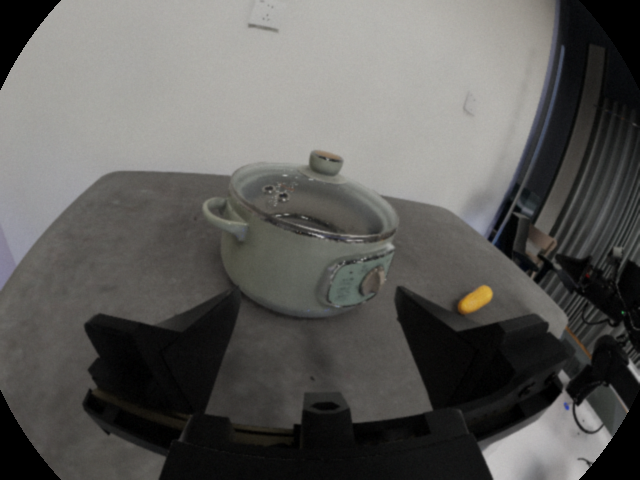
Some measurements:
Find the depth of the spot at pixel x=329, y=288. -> 25.1 cm.
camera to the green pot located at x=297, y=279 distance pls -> 25.3 cm.
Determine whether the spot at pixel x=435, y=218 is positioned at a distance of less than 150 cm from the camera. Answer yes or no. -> Yes.
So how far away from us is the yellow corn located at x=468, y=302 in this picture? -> 38.1 cm.
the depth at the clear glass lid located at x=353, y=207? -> 27.1 cm.
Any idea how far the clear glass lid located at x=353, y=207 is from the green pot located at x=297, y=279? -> 10.1 cm.
